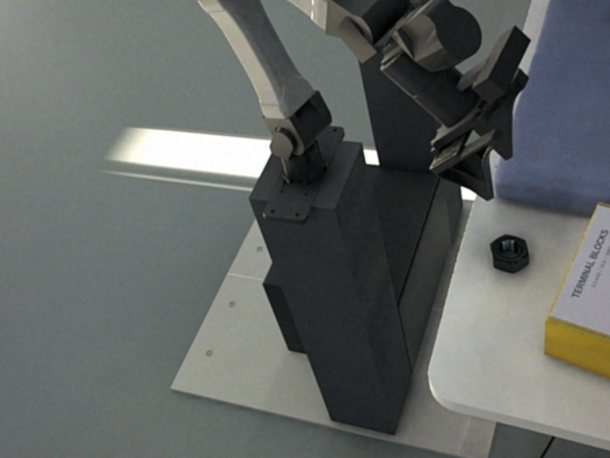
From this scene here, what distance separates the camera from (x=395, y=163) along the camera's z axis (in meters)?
1.86

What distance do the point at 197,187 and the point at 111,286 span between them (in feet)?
1.25

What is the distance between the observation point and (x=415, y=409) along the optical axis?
1.78 meters

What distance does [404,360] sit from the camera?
174.7 centimetres

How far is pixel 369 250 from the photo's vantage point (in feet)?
4.65

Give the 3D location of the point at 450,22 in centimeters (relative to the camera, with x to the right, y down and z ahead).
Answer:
(15.0, -21.3, 86.9)

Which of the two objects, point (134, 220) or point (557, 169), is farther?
point (134, 220)

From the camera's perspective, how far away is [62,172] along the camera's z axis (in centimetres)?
253.5

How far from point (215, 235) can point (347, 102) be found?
587 mm

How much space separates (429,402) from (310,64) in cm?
124.4

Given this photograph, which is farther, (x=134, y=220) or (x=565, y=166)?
(x=134, y=220)

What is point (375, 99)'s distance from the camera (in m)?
1.73

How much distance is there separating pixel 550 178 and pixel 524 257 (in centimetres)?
12.3

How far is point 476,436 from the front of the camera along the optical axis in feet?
5.64

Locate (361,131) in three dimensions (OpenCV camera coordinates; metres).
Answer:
(0.159, -0.277, 2.381)

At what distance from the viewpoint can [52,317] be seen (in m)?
2.16

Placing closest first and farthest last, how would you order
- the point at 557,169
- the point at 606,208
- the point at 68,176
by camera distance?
the point at 606,208 → the point at 557,169 → the point at 68,176
